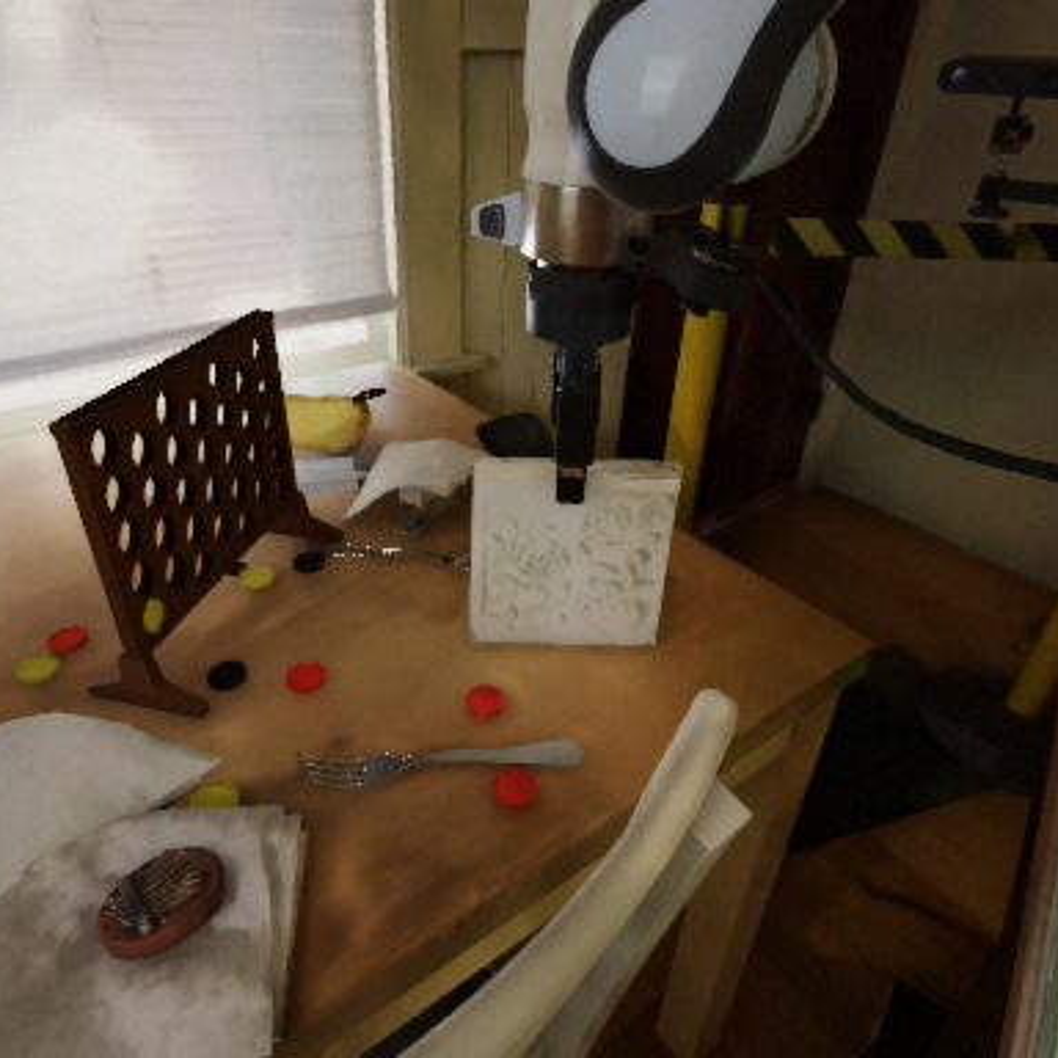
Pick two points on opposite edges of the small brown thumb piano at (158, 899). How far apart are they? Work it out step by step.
Physical size ≈ 5.1 cm
Edge pixels: (140, 868), (184, 941)
Apparent size = √((184 − 140)² + (941 − 868)²) = 85 px
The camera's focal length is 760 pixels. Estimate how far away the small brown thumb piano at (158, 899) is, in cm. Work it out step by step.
Depth = focal length × physical size / apparent size = 760 × 5.1 / 85 = 45.6 cm
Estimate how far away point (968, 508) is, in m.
2.129
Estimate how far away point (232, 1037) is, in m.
0.390
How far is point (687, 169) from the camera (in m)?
0.342
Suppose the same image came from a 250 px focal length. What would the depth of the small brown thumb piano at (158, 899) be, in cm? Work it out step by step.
Depth = focal length × physical size / apparent size = 250 × 5.1 / 85 = 15.0 cm
